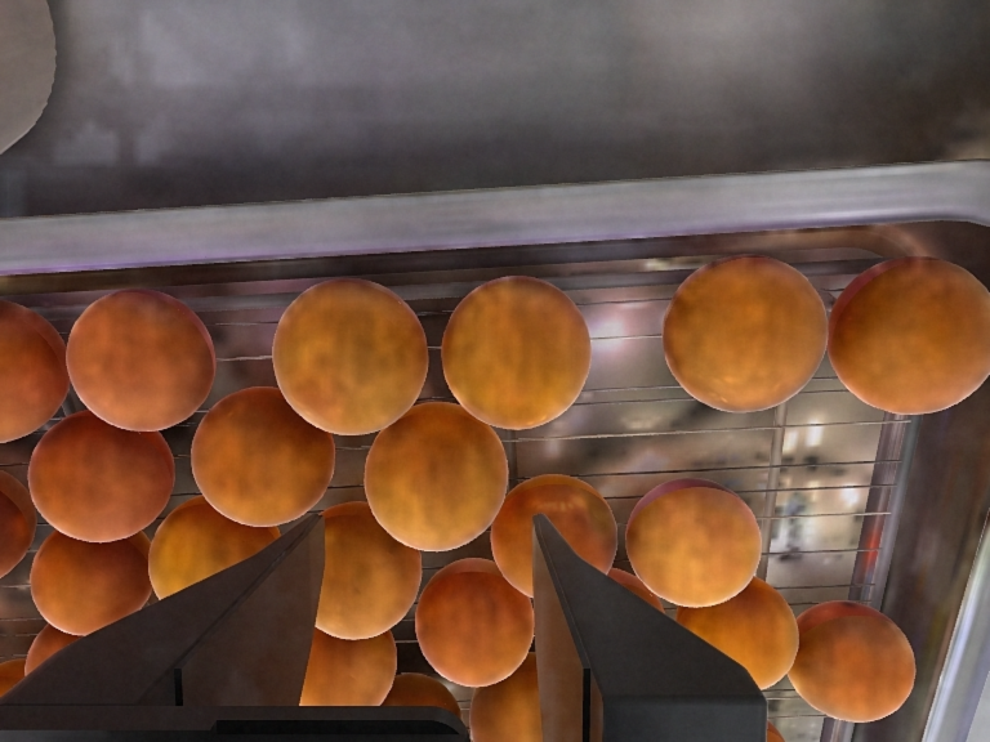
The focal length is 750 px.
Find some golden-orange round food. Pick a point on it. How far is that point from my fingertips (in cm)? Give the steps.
Where the fingertips would meet: pixel (428, 540), depth ≈ 17.0 cm
Golden-orange round food: pixel (460, 483), depth ≈ 18.8 cm
Ahead = object depth - fingertip depth = 18.8 - 17.0 = 1.8 cm
Right of the fingertips ≈ 0.6 cm
Down from the fingertips ≈ -1.0 cm
Total distance = √(ahead² + right² + down²) = √(1.8² + 0.6² + (-1.0)²) = 2.1 cm
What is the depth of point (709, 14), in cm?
18.8
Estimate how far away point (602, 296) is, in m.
0.21
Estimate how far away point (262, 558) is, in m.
0.14
